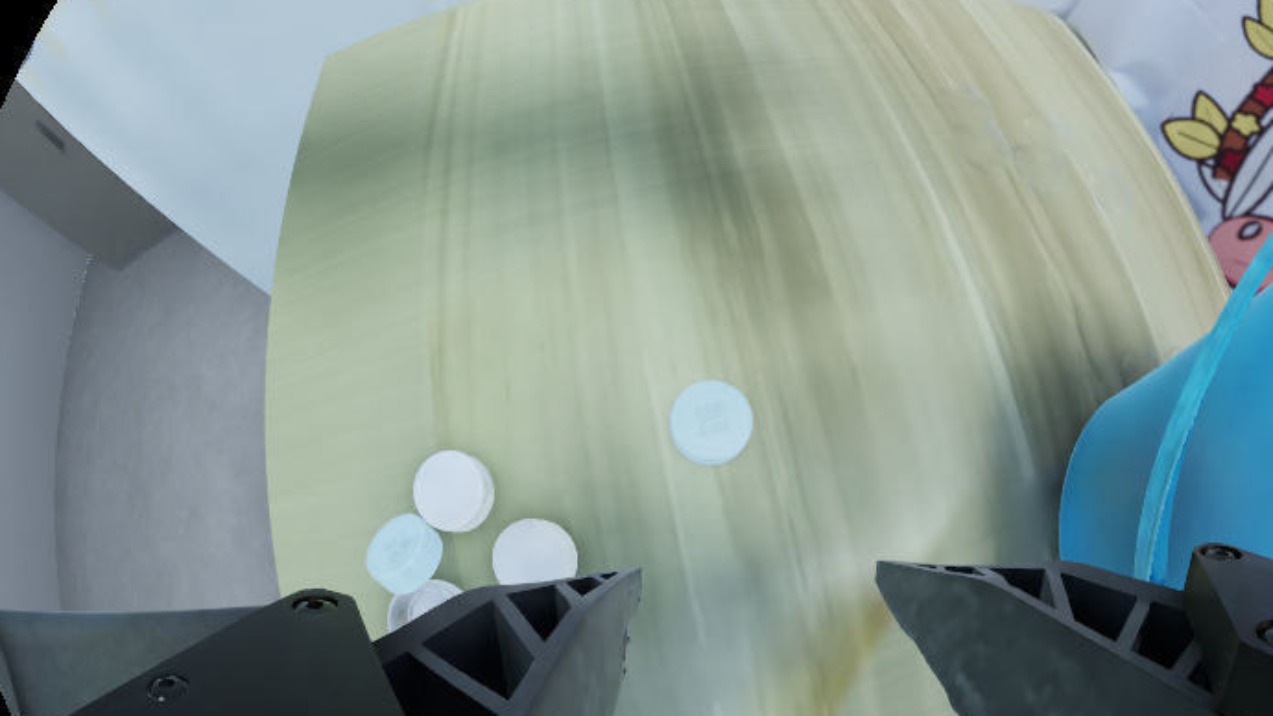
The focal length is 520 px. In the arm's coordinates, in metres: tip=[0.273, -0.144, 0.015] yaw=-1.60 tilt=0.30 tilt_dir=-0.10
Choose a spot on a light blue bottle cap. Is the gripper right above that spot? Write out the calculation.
Light blue bottle cap: pixel (416, 560)
Going straight down, the gripper lands at: (720, 557)
Offset right in the image: about -0.115 m
Offset up in the image: about -0.006 m
Image right, in the arm's axes = (cos(yaw), sin(yaw)) = (cos(-1.60), sin(-1.60)) = (-0.029, -1.000)
Image up, in the arm's axes = (-sin(yaw), cos(yaw)) = (1.000, -0.029)
Move = offset right * image right + offset up * image up = -0.115 * (-0.029, -1.000) + (-0.006) * (1.000, -0.029) = (-0.003, 0.115) m
New position = tip + move = (0.273, -0.144) + (-0.003, 0.115) = (0.270, -0.029) m
Distance to move = sqrt((-0.003)^2 + 0.115^2) = 0.115 m
Lined up (within 0.02 m)? 0.115 >= 0.02, so no
